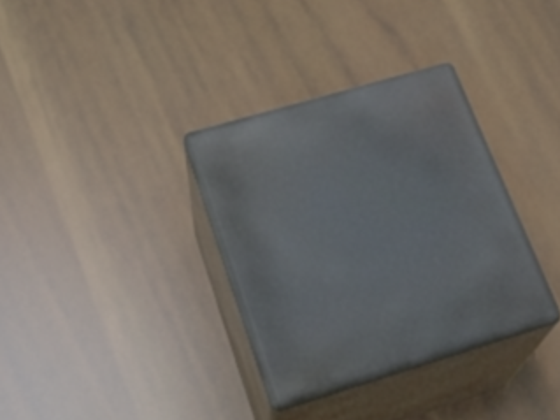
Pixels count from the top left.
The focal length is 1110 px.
Depth reading at pixel (429,90)?
1) 371mm
2) 123mm
3) 214mm
4) 71mm
3
Could you check if the gray block seen at (413,287) is closer to the camera than 150mm?
1) No
2) Yes
1
Depth estimate for pixel (134,120), please.
1) 96mm
2) 159mm
3) 264mm
3
Measure the straight-line distance from the gray block seen at (413,287) to pixel (511,267).
1) 18mm
2) 32mm
1
Is pixel (471,25) in excess of 350mm from the lens?
1) Yes
2) No
2
Hey, which is nearer the camera, pixel (11,273) or pixel (343,287)?
1) pixel (343,287)
2) pixel (11,273)
1
